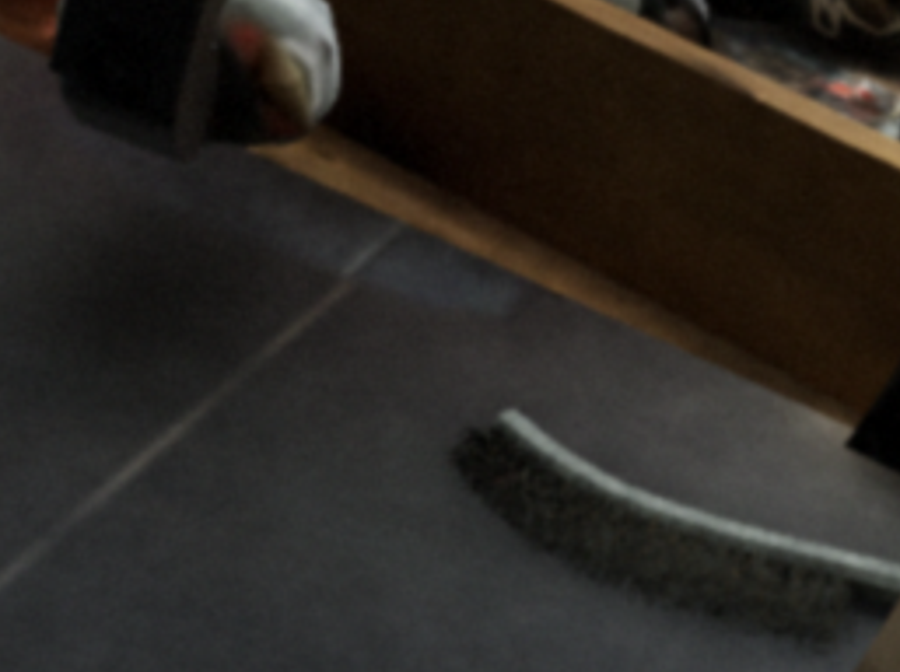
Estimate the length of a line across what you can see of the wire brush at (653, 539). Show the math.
True span ≈ 13.2 cm
Edge pixels: (452, 459), (845, 615)
Apparent span = √((845 - 452)² + (615 - 459)²) = 423 px
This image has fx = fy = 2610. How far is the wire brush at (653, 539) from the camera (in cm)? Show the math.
Distance = focal length × true span / apparent span = 2610 × 13.2 / 423 = 81.4 cm
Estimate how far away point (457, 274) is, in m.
0.920
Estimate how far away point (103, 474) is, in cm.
80.6
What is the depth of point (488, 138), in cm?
97.4
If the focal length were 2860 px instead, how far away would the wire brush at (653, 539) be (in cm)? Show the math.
Distance = focal length × true span / apparent span = 2860 × 13.2 / 423 = 89.2 cm
